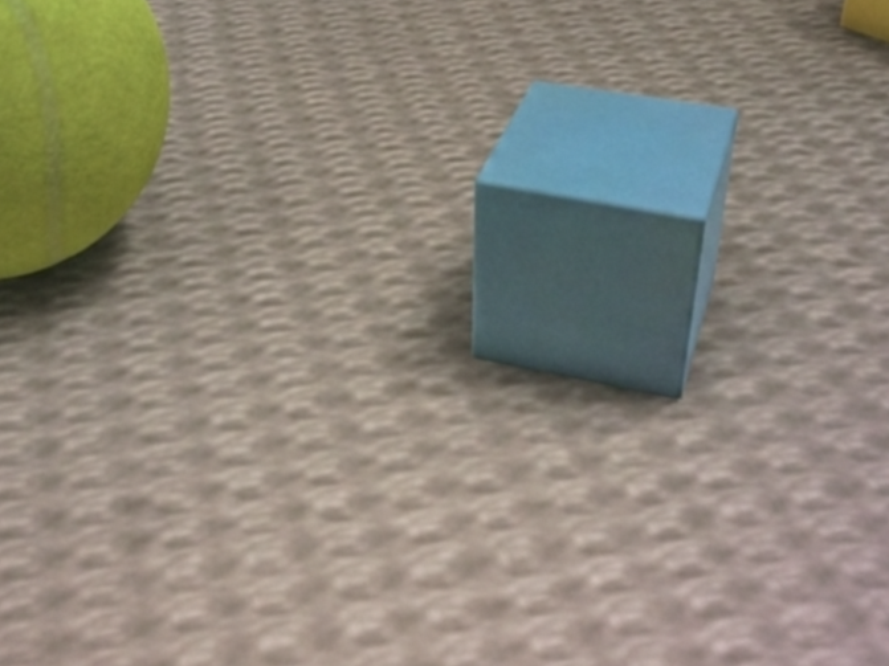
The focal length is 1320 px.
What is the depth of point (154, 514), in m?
0.194
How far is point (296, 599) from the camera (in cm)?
18.0
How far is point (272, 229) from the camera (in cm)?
25.4
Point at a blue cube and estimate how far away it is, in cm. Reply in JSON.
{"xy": [615, 201], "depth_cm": 19.5}
